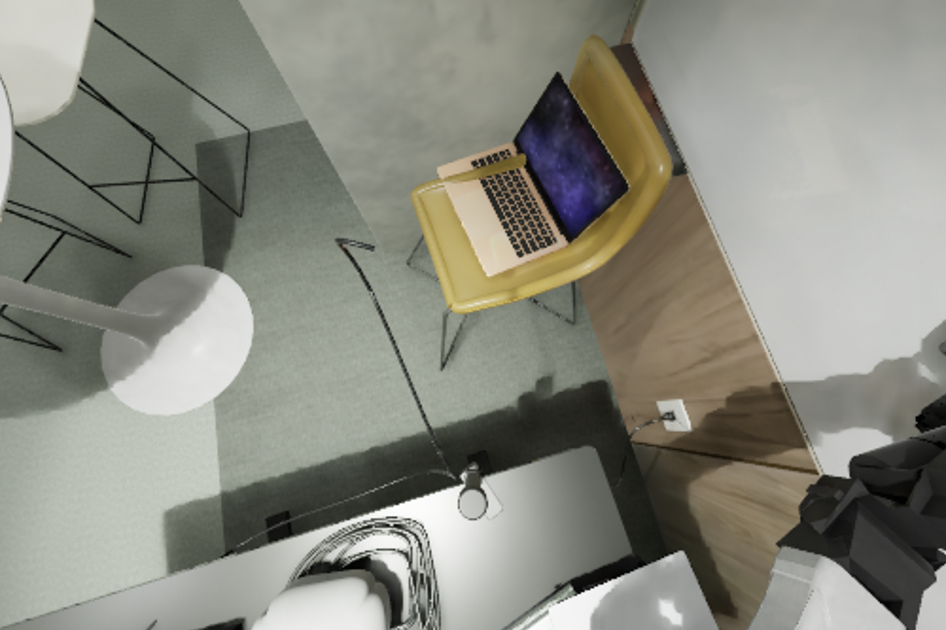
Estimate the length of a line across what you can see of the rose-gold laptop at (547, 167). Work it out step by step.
Real size ~ 34.1 cm
Edges: (461, 221), (599, 135)
Size in pixels = sqrt((599 - 461)**2 + (221 - 135)**2) = 163 px
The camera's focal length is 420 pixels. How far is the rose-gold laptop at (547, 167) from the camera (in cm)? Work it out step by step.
Distance = focal length * real size / size in pixels = 420 * 34.1 / 163 = 87.9 cm
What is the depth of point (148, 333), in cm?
148.6
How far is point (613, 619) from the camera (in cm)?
53.8
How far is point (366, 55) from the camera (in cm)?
84.2
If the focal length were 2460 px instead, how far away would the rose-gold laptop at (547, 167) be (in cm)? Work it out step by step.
Distance = focal length * real size / size in pixels = 2460 * 34.1 / 163 = 514.6 cm
